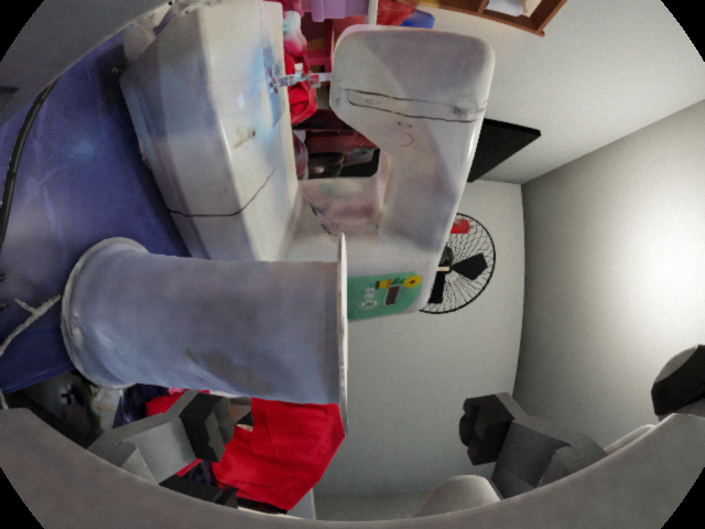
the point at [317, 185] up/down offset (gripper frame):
Up by 12.1 cm.
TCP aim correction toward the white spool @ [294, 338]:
Left by 2.4 cm and up by 1.1 cm.
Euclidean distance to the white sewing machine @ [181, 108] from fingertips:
20.7 cm.
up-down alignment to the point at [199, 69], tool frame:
Up by 16.7 cm.
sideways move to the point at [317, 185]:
Left by 5.0 cm.
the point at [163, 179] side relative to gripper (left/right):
Left.
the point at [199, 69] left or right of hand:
Left.
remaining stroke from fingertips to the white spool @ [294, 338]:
4.2 cm.
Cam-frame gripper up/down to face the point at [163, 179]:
Up.
